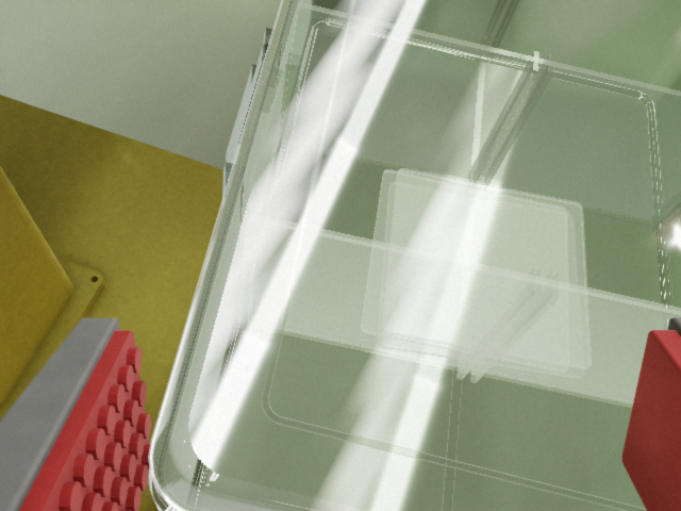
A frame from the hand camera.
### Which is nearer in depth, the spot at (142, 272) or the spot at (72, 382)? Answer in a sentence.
I'd say the spot at (72, 382).

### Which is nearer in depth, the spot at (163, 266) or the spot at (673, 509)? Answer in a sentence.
I'd say the spot at (673, 509).

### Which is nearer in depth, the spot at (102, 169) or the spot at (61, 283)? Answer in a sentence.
I'd say the spot at (61, 283).

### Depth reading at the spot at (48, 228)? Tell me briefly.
Maybe 721 millimetres.

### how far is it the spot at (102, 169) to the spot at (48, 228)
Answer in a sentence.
It comes to 84 millimetres.

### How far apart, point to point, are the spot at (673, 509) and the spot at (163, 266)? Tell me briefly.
roughly 655 millimetres

